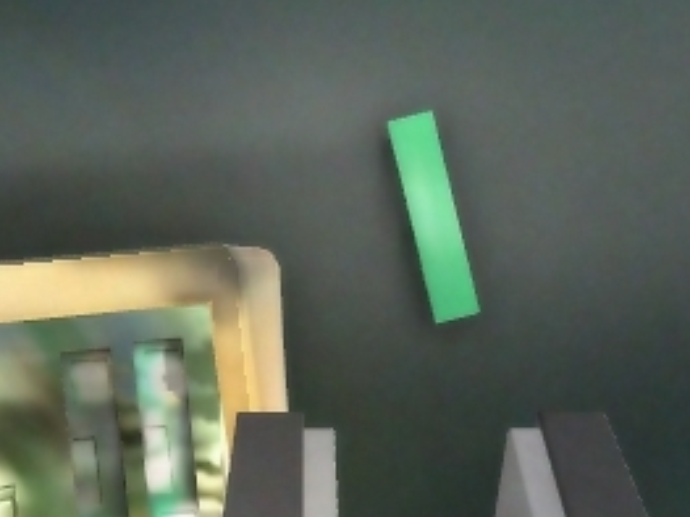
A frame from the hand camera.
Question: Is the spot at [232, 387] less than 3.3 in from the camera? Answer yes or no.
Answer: No.

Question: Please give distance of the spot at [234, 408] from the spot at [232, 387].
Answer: approx 0.1 in

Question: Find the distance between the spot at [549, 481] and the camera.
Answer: Looks like 3.6 in.

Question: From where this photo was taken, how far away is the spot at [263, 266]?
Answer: About 6.2 in from the camera.

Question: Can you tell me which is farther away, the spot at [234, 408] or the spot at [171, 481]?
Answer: The spot at [171, 481] is farther.

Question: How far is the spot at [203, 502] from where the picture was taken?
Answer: Looks like 7.0 in.

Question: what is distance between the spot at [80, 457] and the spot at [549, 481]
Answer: About 3.9 in, straight-line.

